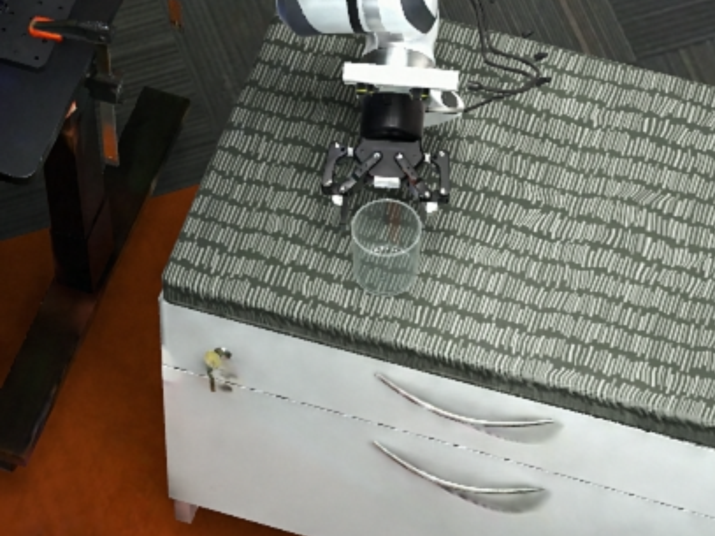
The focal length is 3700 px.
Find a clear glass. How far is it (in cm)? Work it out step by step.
Pixel: (375, 248)
Edge pixels: (386, 198), (386, 296)
Apparent size = 296 - 198 = 98 px
Actual size: about 11.5 cm
Distance = focal length * actual size / apparent size = 3700 * 11.5 / 98 = 434.2 cm
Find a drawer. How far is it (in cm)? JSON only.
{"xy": [548, 524], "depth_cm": 451.9}
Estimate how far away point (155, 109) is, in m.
5.084
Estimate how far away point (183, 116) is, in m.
5.086
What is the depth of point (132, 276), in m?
5.021
